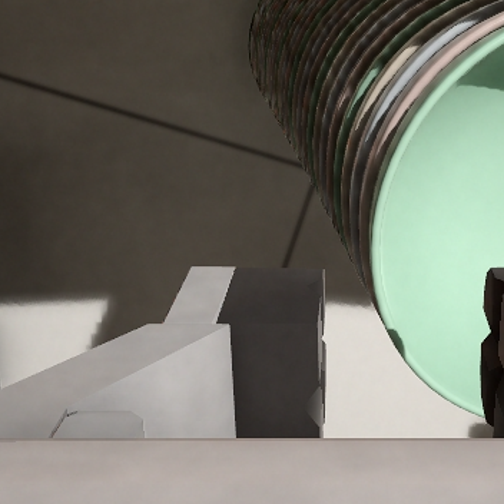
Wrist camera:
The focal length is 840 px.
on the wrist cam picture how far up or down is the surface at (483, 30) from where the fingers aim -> Up 29 mm.
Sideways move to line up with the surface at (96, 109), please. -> Left 118 mm.
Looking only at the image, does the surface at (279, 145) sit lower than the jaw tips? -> No.
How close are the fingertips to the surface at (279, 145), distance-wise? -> Approx. 295 mm.
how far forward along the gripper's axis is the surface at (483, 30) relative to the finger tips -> Approx. 43 mm.
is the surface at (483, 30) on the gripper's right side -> Yes.
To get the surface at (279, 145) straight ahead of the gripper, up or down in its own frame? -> Down.
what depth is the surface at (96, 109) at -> Approx. 364 mm.
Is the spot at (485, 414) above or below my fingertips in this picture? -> Below.
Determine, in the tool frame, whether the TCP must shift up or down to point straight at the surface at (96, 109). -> Down.
